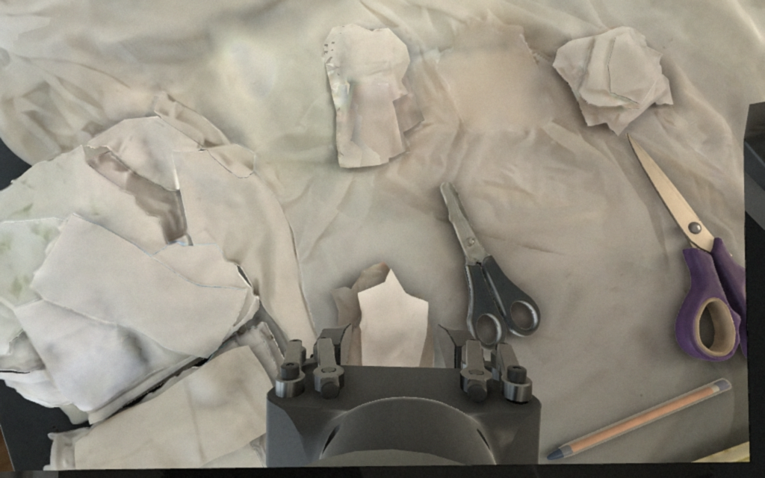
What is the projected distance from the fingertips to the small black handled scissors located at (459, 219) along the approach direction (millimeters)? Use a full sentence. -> The small black handled scissors located at (459, 219) lies ahead of the gripper tips, along the gripper axis, by 46 mm.
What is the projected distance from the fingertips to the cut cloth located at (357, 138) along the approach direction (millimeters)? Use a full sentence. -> The cut cloth located at (357, 138) lies ahead of the gripper tips, along the gripper axis, by 54 mm.
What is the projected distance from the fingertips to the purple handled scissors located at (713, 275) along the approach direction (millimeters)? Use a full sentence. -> The purple handled scissors located at (713, 275) lies ahead of the gripper tips, along the gripper axis, by 28 mm.
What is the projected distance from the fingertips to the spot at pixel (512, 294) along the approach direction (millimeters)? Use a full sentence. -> The spot at pixel (512, 294) lies ahead of the gripper tips, along the gripper axis, by 31 mm.
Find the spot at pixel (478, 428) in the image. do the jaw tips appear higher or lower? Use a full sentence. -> The jaw tips are higher in the image.
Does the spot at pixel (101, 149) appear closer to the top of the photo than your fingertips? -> Yes.
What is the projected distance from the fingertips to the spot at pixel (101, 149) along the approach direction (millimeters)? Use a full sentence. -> The spot at pixel (101, 149) lies ahead of the gripper tips, along the gripper axis, by 46 mm.
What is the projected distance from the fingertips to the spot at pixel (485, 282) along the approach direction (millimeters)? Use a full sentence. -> The spot at pixel (485, 282) lies ahead of the gripper tips, along the gripper axis, by 34 mm.
